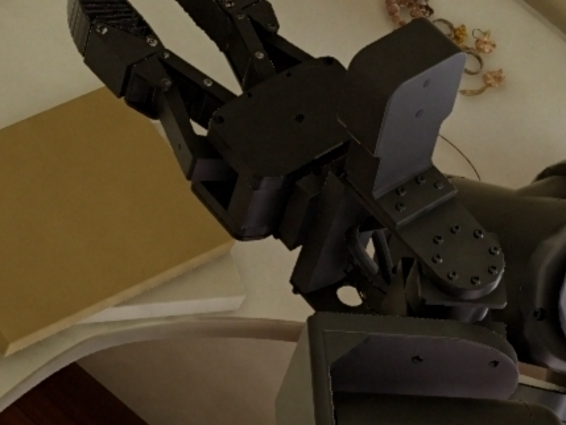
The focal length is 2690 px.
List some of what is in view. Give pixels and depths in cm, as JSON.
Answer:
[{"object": "book", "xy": [60, 203], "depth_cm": 191.2}]

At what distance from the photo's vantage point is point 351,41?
213.9cm

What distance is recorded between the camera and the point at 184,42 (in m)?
2.082

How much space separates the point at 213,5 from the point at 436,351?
0.224m

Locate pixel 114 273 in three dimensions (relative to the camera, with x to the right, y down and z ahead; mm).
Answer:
(-119, 43, 1895)

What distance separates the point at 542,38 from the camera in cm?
220.9

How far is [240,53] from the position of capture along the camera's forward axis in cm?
132.5

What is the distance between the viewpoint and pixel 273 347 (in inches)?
105.21

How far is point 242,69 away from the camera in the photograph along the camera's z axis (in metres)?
1.327

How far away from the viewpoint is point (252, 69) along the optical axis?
131.4cm

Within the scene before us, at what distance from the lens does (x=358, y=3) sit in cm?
216.4

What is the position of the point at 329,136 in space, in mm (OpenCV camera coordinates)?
(22, -36, 1273)
